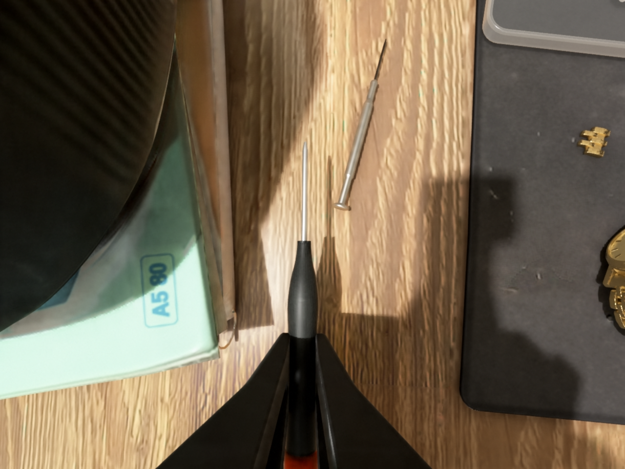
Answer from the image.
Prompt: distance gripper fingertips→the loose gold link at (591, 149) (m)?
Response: approx 0.130 m

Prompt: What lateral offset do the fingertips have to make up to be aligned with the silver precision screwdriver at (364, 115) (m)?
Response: Roughly 0.025 m to the right.

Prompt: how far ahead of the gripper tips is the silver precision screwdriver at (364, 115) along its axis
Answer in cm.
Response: Around 5.5 cm forward.

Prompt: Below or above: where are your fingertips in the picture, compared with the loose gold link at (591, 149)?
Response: In the picture, the fingertips are below the loose gold link at (591, 149).

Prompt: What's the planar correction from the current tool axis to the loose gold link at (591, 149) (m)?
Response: Shift 0.109 m to the right and 0.060 m up.

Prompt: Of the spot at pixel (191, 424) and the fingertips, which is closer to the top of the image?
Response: The fingertips are nearer the top of the image than the spot at pixel (191, 424).

